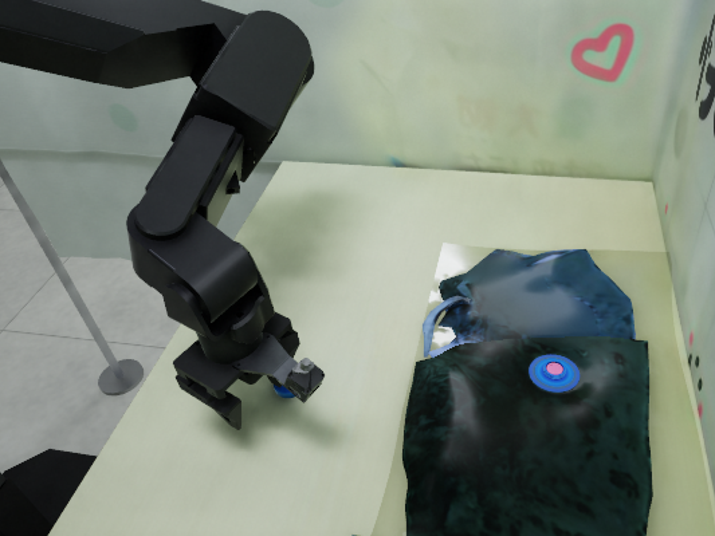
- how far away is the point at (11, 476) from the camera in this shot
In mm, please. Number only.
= 1249
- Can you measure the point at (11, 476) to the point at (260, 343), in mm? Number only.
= 949
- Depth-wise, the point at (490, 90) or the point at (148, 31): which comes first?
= point at (148, 31)
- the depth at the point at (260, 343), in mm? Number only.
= 588
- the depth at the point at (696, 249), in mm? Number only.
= 652
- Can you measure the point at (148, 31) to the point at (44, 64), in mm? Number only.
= 99
